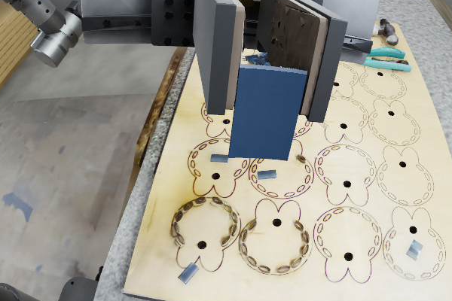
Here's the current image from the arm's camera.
Need to know the nearer one: the flat blue rectangle seen at x=282, y=93 or the teal handled pliers seen at x=381, y=63.
Answer: flat blue rectangle
Tell me if the flat blue rectangle seen at x=282, y=93 would slide into a 30 mm opening without touching the sides. (yes/no)
Answer: yes
